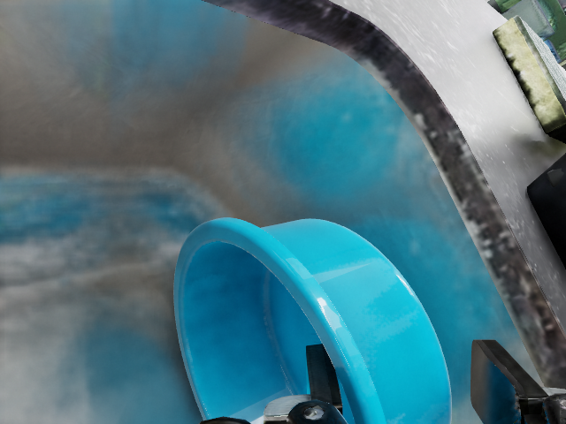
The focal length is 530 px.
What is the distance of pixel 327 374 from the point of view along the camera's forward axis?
141 mm

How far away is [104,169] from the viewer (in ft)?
0.70

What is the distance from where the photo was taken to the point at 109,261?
227mm

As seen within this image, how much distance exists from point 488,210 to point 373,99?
0.06m

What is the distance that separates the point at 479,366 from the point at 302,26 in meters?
0.11

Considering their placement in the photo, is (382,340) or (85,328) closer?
(382,340)

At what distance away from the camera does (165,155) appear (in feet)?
0.74

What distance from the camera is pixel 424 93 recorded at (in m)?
0.18

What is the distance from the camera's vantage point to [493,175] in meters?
0.19

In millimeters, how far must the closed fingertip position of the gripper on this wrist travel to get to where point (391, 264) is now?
33

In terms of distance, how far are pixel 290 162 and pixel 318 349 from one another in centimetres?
9.1

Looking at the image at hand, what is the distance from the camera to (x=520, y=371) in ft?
0.46

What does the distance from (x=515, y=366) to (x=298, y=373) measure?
0.364 feet

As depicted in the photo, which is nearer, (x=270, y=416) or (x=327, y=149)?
(x=270, y=416)

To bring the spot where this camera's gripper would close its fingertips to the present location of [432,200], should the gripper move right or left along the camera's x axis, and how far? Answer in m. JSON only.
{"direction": "right", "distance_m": 0.020}

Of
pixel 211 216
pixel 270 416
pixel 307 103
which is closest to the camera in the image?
pixel 270 416

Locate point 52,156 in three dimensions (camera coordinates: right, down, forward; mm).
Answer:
(-82, -20, 190)

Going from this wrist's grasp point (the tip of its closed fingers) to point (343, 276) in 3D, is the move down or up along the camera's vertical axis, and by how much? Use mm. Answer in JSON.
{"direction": "up", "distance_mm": 31}

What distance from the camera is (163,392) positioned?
0.722 feet

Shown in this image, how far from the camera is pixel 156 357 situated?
22.5 cm

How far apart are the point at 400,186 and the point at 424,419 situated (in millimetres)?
87

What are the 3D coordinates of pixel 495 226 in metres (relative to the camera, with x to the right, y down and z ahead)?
(0.072, 0.005, 0.180)

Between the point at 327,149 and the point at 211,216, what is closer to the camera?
the point at 327,149

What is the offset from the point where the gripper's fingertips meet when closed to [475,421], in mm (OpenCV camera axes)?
(34, 27, 29)

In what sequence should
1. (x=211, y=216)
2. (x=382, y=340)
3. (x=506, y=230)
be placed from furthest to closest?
(x=211, y=216) → (x=506, y=230) → (x=382, y=340)

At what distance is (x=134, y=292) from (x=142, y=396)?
4.3 centimetres

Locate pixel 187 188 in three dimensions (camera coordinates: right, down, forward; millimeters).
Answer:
(-44, -11, 246)
